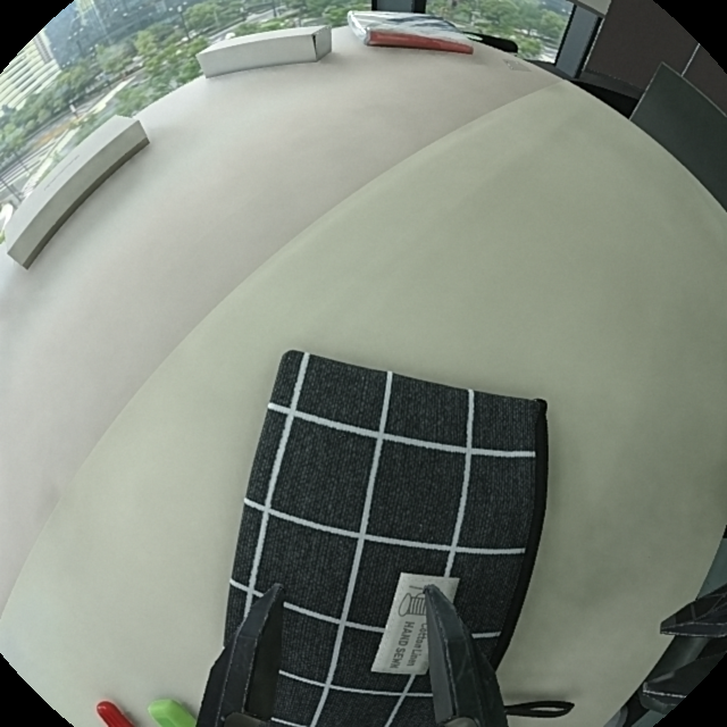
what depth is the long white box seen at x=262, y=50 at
256 mm
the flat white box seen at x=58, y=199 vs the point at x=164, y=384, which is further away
The flat white box seen at x=58, y=199
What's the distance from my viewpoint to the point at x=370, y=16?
305 mm
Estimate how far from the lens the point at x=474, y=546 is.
106 mm
